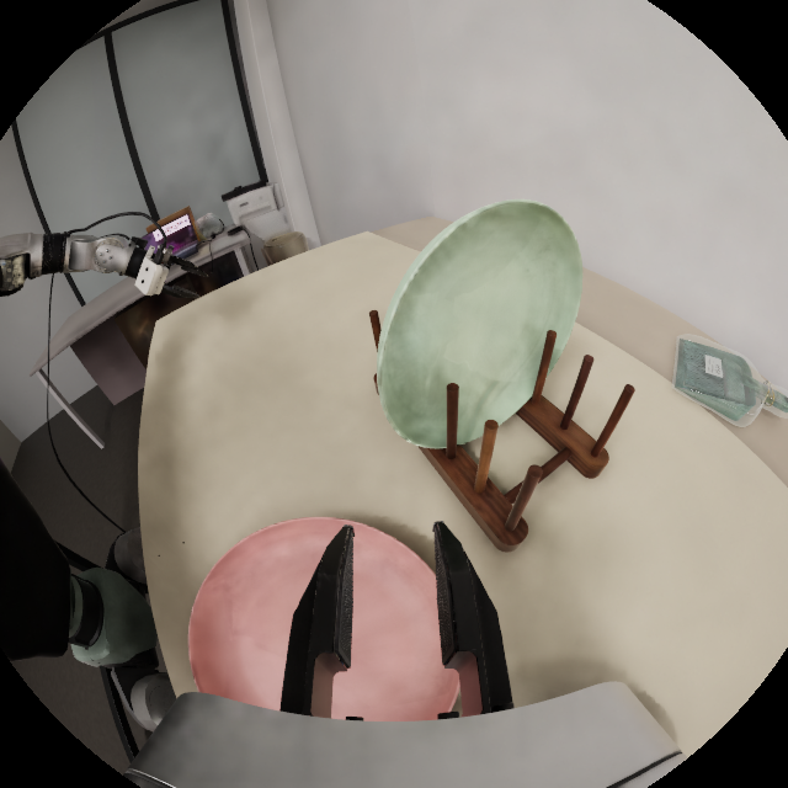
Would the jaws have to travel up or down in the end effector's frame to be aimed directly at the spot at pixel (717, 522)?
down
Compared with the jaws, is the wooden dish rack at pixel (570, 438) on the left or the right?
right
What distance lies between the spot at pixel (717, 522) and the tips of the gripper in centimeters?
30.7 centimeters
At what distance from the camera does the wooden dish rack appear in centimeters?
24.7 centimeters
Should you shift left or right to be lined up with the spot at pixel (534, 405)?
right
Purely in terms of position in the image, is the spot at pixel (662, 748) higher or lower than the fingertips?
lower
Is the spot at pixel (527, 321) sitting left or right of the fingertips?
right
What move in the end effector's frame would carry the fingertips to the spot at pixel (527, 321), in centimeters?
right 11.2 centimeters, then up 3.5 centimeters, then forward 17.3 centimeters
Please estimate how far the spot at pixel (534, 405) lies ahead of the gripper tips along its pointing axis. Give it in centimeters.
16.1 centimeters
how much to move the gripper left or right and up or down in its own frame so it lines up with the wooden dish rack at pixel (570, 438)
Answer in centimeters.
right 15.2 centimeters, then down 5.0 centimeters
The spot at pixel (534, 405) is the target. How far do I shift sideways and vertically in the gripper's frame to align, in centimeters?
right 13.0 centimeters, then down 4.1 centimeters
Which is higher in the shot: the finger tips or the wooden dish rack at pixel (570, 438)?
the wooden dish rack at pixel (570, 438)
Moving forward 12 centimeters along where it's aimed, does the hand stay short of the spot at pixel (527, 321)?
yes
